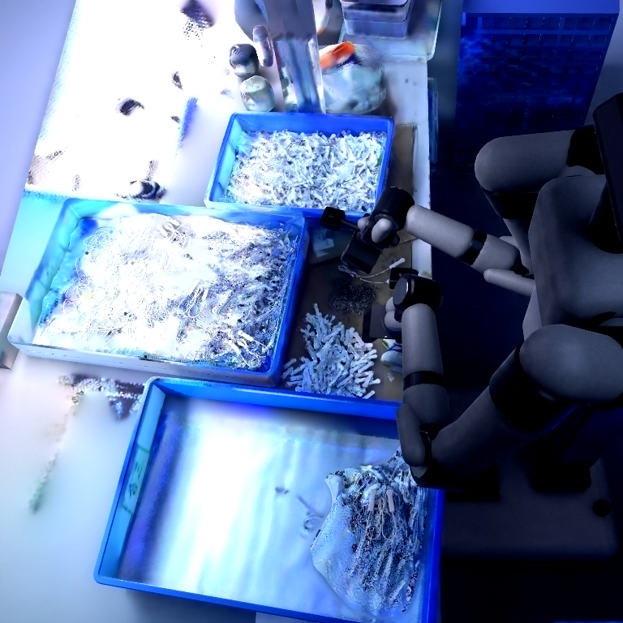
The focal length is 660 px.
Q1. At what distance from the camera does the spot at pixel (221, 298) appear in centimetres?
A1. 147

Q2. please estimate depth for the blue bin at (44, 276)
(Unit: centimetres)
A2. 160

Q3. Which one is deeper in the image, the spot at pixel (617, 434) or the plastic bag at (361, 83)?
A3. plastic bag at (361, 83)

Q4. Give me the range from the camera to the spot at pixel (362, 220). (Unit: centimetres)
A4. 124

